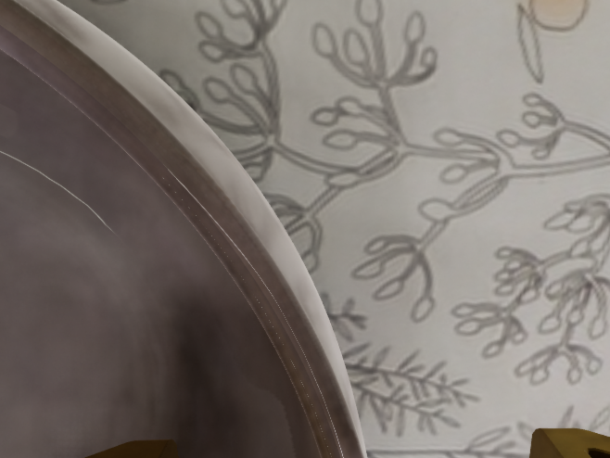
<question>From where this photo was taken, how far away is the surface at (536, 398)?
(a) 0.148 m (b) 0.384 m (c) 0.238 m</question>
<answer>a</answer>
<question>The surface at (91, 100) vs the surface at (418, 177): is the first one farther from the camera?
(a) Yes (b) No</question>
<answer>b</answer>
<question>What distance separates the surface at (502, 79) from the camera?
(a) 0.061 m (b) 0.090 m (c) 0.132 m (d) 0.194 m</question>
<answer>c</answer>
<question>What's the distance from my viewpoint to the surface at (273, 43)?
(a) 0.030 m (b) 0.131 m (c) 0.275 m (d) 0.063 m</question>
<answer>b</answer>
